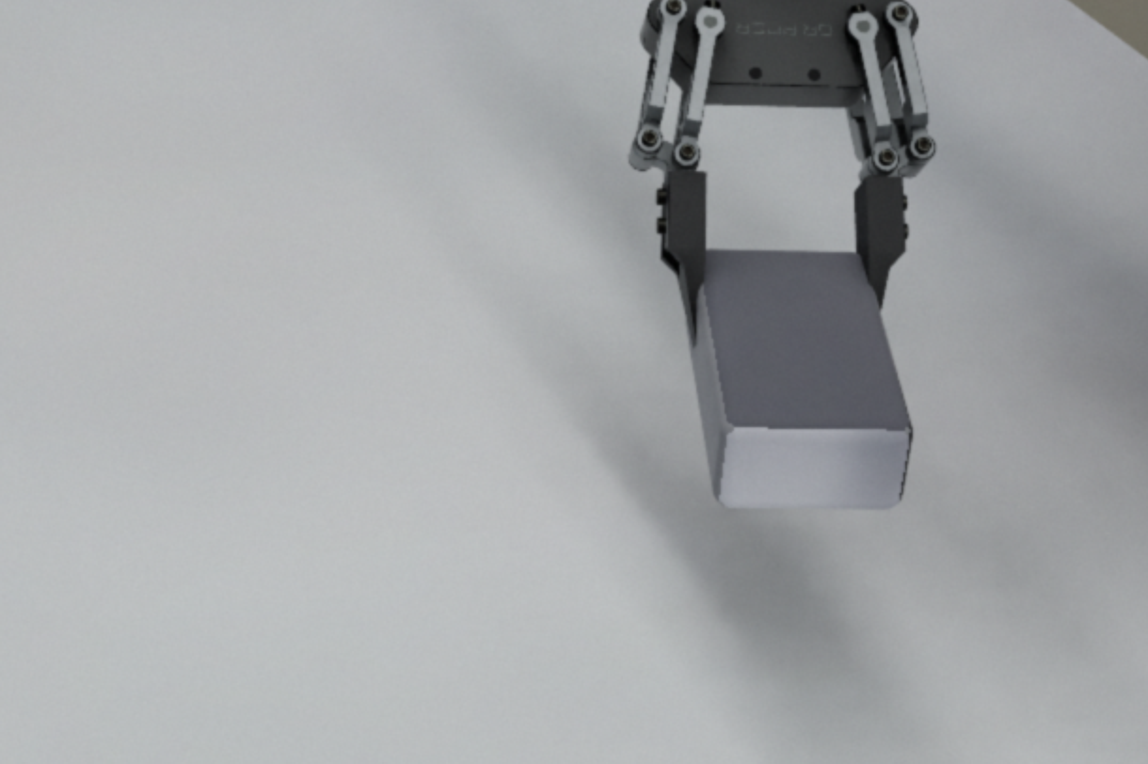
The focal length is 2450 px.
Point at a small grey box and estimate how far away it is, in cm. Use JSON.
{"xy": [832, 428], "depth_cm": 74.8}
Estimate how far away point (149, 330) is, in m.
0.949
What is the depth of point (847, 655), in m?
0.816
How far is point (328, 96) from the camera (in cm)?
110.8
